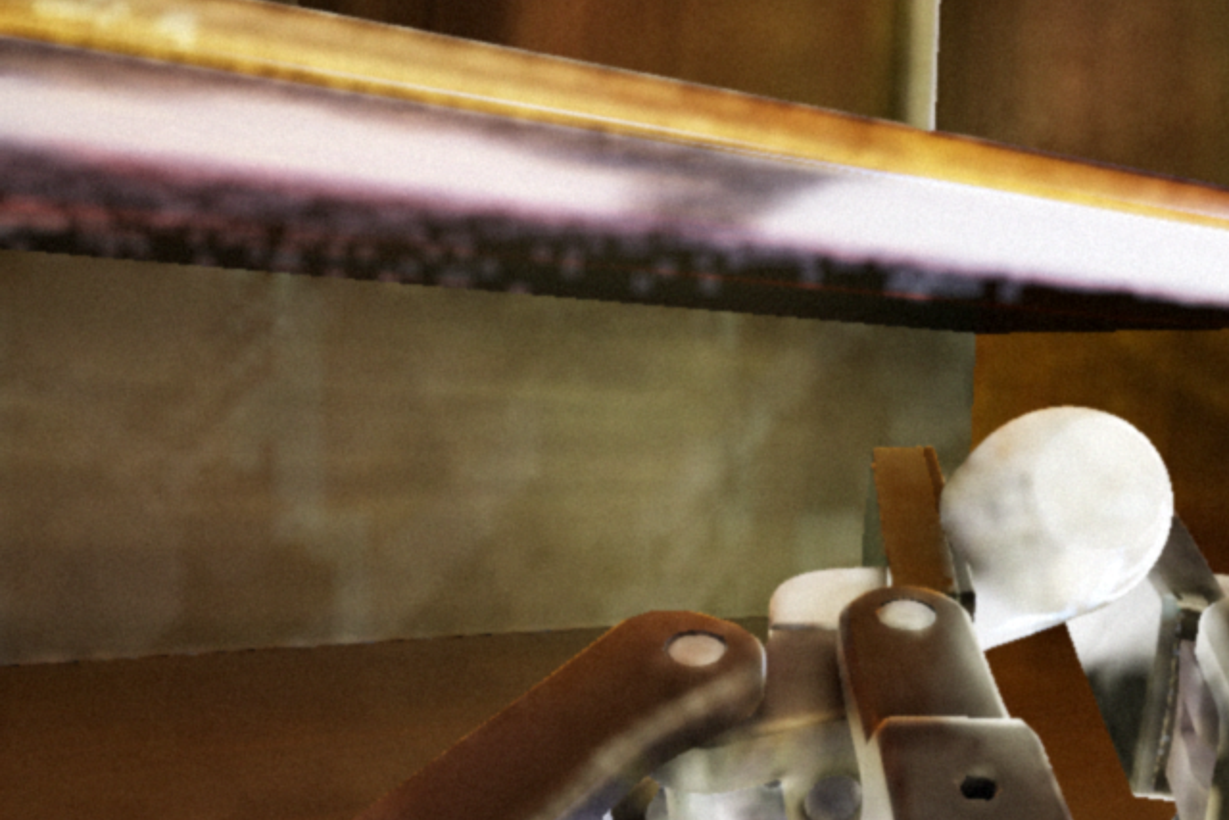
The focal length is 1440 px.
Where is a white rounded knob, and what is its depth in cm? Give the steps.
Location: (1053, 550)
Edges: (1023, 415), (1092, 612)
Apparent span = √((1092 − 1023)² + (612 − 415)²) = 209 px
Real span ≈ 1.9 cm
Depth = focal length × real span ÷ apparent span = 1440 × 1.9 ÷ 209 = 13.1 cm
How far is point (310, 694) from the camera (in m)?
0.325
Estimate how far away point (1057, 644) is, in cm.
43.6
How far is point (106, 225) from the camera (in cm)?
27.1
